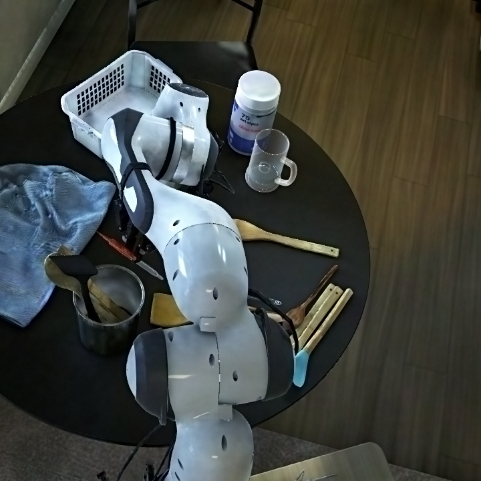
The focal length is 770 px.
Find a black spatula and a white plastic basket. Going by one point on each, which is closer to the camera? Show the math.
Black spatula: at (79, 265), depth ≈ 149.5 cm
White plastic basket: at (88, 122), depth ≈ 201.8 cm
Compare the depths: 149.5 < 201.8
Closer: black spatula
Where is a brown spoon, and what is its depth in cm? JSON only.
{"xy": [297, 320], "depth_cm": 179.4}
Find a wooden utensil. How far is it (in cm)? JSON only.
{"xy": [250, 234], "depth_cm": 191.6}
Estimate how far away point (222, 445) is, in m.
0.963
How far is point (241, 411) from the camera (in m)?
1.669
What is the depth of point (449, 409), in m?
2.605
